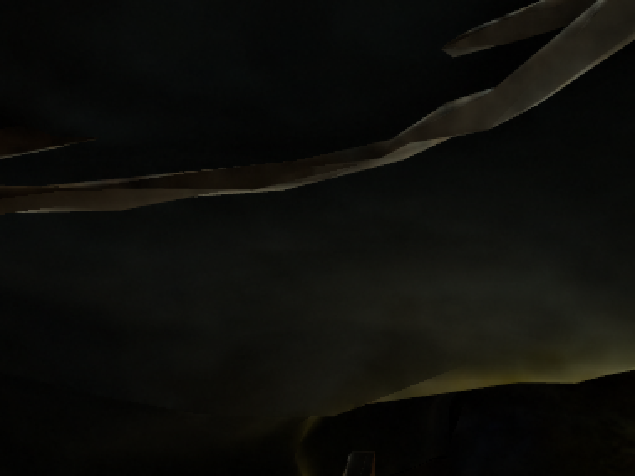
**By how much should the gripper move forward to bring its tips level with the surface at (x=190, y=450)? Report lengths in millimetres.**
About 45 millimetres

**how far till the fingertips are even with the surface at (x=203, y=439)
Report lengths in millimetres.**
About 45 millimetres

**Could you tell me how far to the left or right the surface at (x=190, y=450) is from the fingers? Report lengths in millimetres.**
Left by 115 millimetres

